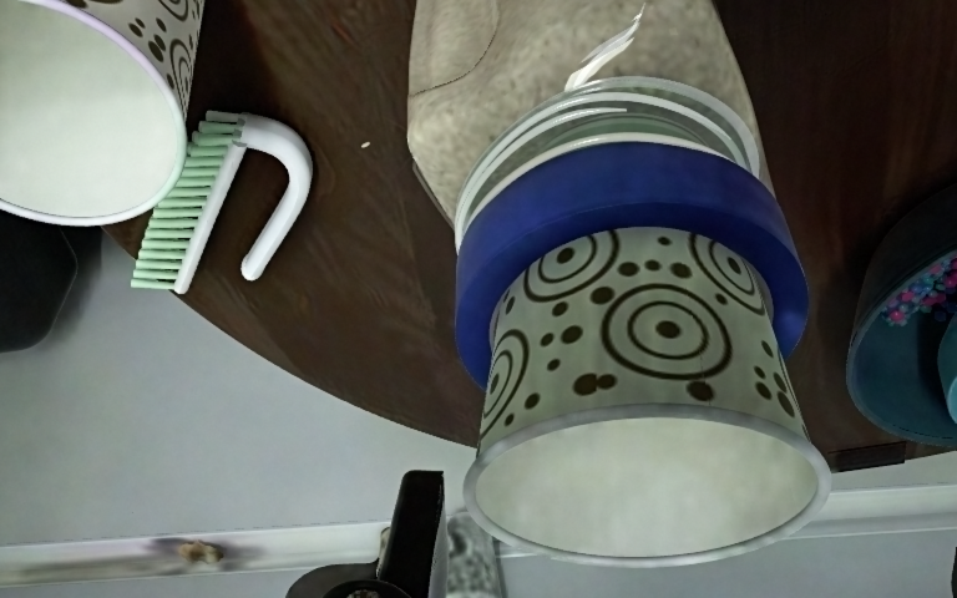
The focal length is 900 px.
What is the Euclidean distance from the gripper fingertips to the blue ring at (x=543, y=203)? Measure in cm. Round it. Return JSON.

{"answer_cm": 9}

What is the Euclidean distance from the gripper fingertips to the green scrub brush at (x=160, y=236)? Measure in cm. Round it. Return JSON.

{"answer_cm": 33}

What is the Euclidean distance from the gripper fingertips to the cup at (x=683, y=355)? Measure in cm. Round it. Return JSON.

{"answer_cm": 4}

